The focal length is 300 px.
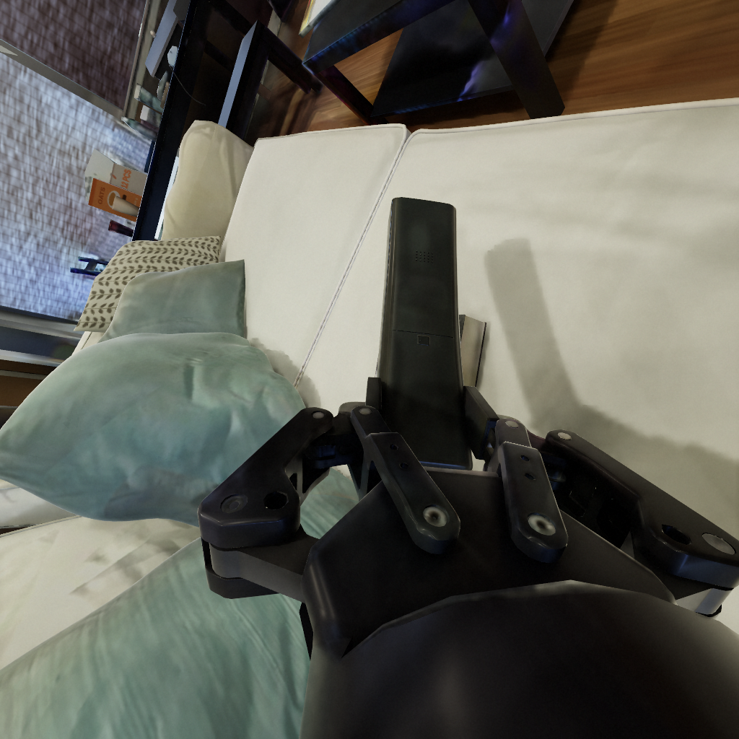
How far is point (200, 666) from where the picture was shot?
0.727 feet

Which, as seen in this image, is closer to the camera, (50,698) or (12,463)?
(50,698)

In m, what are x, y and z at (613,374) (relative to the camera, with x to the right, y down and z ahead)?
(0.162, 0.004, 0.202)

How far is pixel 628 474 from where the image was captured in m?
0.100

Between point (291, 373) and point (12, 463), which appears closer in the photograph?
point (12, 463)

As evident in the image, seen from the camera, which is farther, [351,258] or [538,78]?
[538,78]

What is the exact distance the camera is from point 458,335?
18.1 cm

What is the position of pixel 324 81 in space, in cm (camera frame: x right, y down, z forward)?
(-16.4, -104.6, 110.3)

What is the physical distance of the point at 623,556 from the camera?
0.073 metres

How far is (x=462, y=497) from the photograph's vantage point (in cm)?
8.6

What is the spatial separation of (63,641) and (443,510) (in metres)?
0.399

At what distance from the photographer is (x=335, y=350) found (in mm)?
479

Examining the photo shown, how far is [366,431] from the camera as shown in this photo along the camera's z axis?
107 mm

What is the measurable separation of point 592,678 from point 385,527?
0.159ft

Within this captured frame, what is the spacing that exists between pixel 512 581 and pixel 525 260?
258 millimetres

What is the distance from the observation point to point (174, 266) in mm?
976

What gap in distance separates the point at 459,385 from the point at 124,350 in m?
0.540
